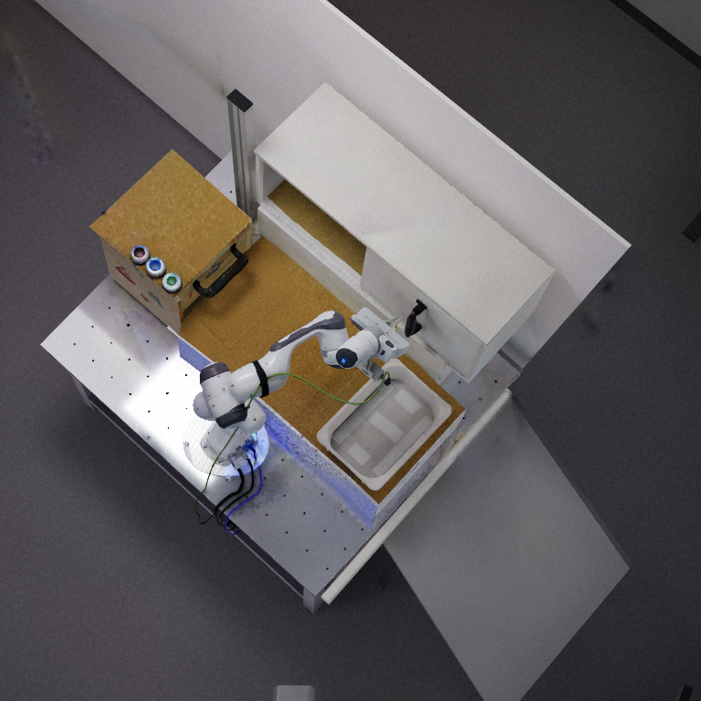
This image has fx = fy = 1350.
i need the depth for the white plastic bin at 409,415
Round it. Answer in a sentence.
It's 16 feet away.
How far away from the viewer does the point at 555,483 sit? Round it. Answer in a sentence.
It's roughly 16 feet from the lens.
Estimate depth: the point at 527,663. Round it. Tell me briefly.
Close to 16 feet.
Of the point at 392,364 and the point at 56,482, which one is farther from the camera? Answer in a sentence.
The point at 56,482 is deeper.
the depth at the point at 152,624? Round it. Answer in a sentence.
It's about 18 feet away.
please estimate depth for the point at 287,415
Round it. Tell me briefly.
Around 16 feet.
